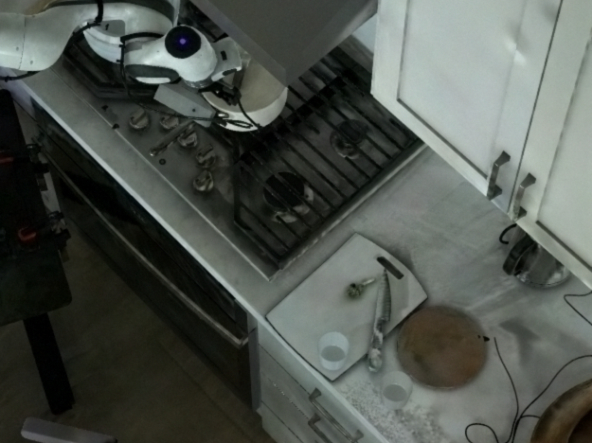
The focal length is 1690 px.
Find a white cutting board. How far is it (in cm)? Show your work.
Position in the image: (360, 259)
Edge pixels: (296, 353), (398, 259)
Span in the image = √((398 − 296)² + (353 − 259)²) = 139 px
Physical span ≈ 31.2 cm
Depth = focal length × physical span ÷ span in the image = 1690 × 31.2 ÷ 139 = 379.3 cm
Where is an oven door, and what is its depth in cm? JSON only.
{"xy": [98, 233], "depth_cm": 438.3}
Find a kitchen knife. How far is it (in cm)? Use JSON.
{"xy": [374, 345], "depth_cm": 358.8}
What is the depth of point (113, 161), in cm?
385.2
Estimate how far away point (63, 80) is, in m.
3.95
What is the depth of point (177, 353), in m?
4.63
